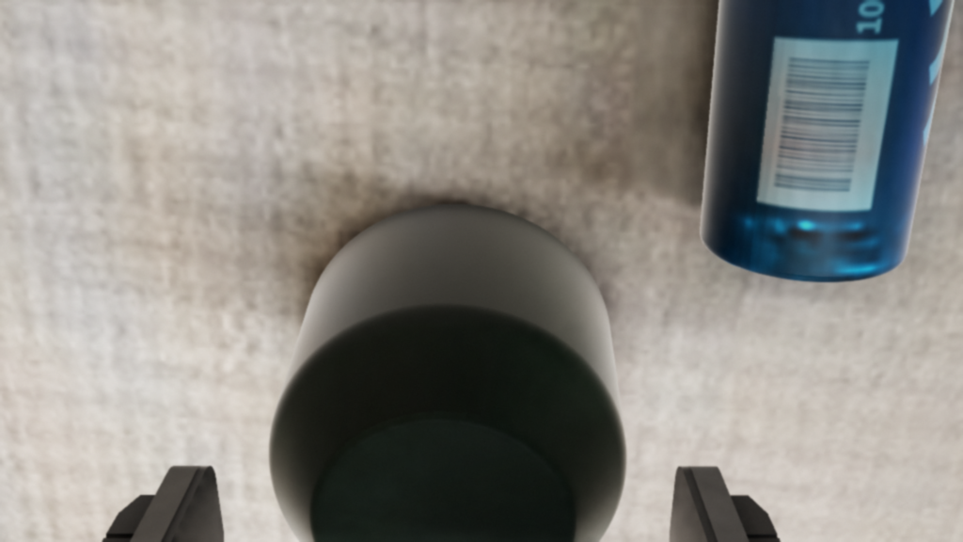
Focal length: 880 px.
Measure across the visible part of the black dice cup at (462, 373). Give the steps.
True size ≈ 6.4 cm
Opposite edges: (287, 373), (616, 373)
Size in the image = 616 - 287 = 329 px
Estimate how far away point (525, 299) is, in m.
0.168
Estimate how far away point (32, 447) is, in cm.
23.2
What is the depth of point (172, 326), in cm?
21.7
